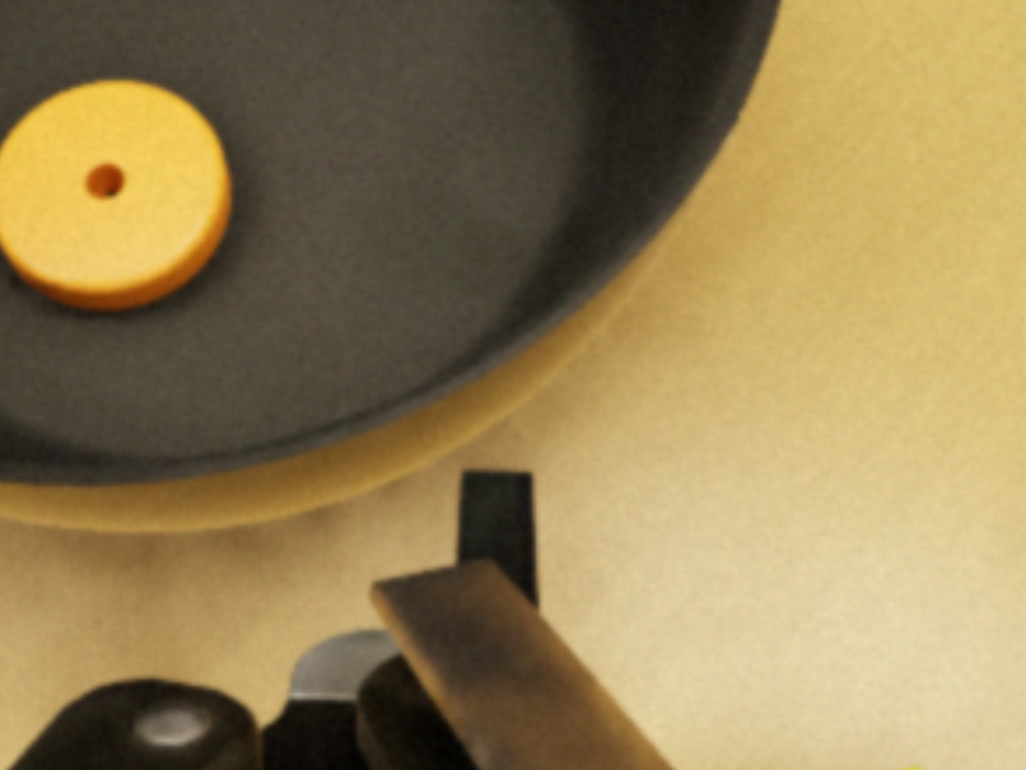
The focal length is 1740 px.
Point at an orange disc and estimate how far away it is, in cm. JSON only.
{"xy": [141, 253], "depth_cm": 26.7}
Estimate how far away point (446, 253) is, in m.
0.275
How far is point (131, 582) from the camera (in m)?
0.259
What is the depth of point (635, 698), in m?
0.248
